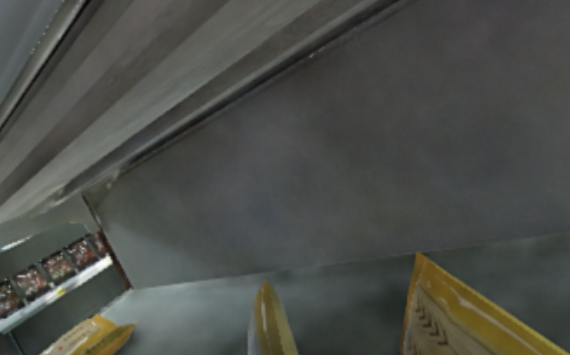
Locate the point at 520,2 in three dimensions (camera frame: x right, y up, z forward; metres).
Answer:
(0.197, 0.153, 0.379)

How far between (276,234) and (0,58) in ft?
1.794

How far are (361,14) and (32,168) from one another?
37.0cm

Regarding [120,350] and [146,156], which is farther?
[146,156]

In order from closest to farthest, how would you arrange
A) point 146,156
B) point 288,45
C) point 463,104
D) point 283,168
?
point 288,45, point 463,104, point 283,168, point 146,156

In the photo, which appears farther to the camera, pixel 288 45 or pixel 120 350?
pixel 120 350

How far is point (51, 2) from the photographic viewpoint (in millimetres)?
64

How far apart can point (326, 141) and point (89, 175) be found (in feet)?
1.245

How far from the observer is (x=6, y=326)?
1.318 meters

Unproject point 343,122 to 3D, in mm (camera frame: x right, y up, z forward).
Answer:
(65, 68, 491)

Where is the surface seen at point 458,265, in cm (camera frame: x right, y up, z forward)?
(17.5, -9.4, 45.2)

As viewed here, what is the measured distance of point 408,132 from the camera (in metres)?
0.463

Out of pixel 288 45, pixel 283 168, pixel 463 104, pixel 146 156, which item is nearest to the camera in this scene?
pixel 288 45

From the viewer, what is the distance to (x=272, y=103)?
1.725 feet

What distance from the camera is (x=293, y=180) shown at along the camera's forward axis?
21.98 inches

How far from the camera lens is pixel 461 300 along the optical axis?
0.257 m

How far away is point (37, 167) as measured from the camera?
280 millimetres

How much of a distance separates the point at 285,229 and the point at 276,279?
0.272 feet

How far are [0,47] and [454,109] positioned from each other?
42.7 cm

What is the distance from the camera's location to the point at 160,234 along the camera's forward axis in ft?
2.518

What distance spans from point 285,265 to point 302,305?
0.134m

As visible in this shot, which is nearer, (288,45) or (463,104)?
(288,45)

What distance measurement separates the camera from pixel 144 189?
2.418 ft
